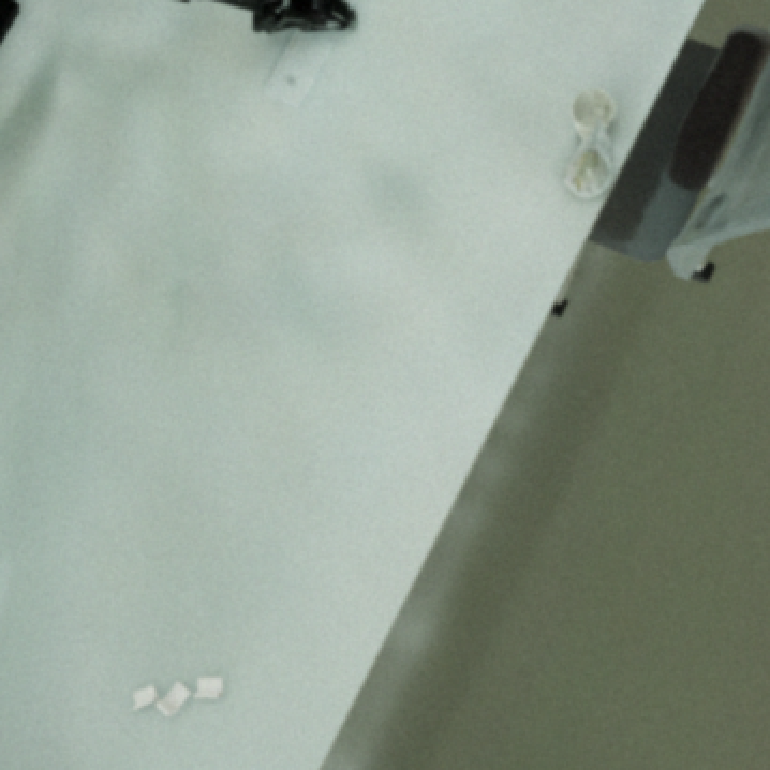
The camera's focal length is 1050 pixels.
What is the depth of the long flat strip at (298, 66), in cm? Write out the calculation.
Real size ≈ 13.8 cm
Edges: (281, 99), (318, 30)
Apparent size = √((318 − 281)² + (99 − 30)²) = 78 px
Distance = focal length × real size / apparent size = 1050 × 13.8 / 78 = 185.8 cm
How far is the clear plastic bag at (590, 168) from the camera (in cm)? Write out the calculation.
Real size ≈ 9.7 cm
Edges: (572, 192), (611, 142)
Apparent size = √((611 − 572)² + (192 − 142)²) = 63 px
Distance = focal length × real size / apparent size = 1050 × 9.7 / 63 = 161.7 cm
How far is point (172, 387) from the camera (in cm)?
174.4
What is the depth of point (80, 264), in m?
1.809
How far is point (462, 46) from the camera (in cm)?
177.0
